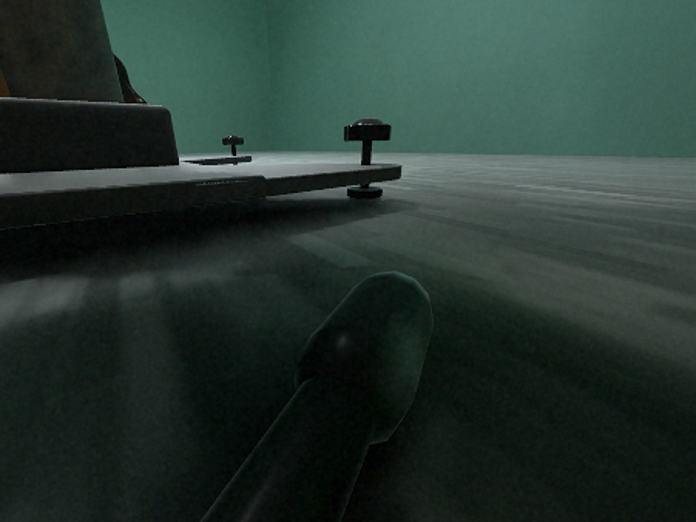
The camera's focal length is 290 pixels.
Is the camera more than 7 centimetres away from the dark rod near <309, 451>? No
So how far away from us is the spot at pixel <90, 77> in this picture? 33.7 centimetres
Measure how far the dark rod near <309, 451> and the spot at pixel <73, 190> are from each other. 23.1 centimetres
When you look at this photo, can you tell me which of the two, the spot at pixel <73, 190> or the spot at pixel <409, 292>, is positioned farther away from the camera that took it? The spot at pixel <73, 190>
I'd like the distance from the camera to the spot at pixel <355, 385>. 6.8 centimetres
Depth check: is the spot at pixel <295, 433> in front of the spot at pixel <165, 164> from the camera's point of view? Yes
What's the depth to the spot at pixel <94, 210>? 18.3 centimetres
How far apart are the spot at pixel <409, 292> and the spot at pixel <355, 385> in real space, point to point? 4.3 centimetres
